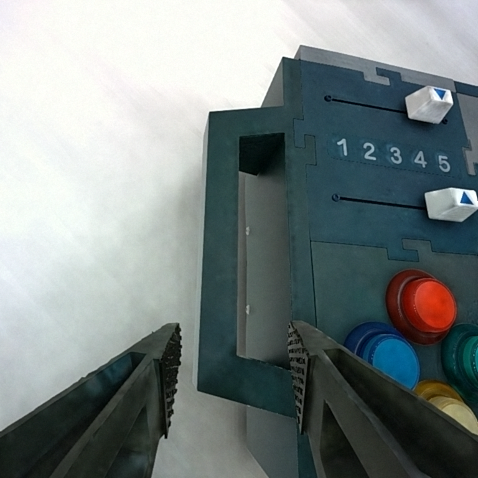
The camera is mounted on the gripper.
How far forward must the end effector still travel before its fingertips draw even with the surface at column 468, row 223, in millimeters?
71

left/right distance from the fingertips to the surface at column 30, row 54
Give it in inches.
5.9 to the left

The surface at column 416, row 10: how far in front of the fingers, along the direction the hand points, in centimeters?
34.1

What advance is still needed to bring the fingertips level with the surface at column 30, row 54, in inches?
7.2

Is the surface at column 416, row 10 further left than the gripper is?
no

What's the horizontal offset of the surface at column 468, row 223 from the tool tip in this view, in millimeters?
119 to the right

